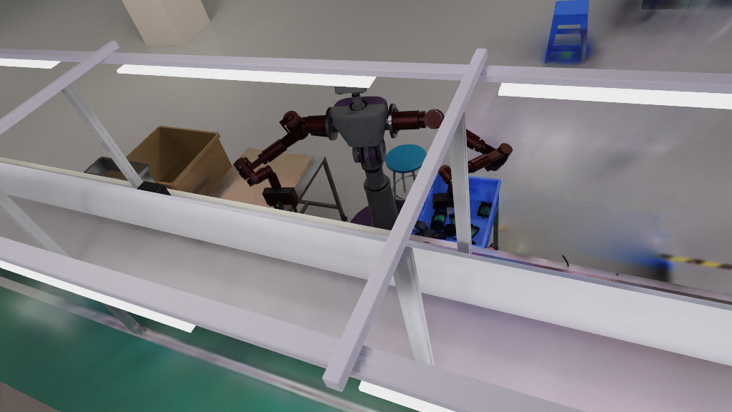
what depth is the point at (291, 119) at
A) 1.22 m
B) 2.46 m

B) 2.46 m

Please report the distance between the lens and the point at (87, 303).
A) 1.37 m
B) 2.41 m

B) 2.41 m

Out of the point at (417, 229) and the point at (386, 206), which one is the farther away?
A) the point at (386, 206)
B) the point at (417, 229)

A) the point at (386, 206)

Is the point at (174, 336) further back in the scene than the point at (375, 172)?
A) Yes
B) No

B) No

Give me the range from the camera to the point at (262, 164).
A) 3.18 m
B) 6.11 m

A) 3.18 m

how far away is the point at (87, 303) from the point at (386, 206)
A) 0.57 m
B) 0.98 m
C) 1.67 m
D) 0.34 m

C) 1.67 m

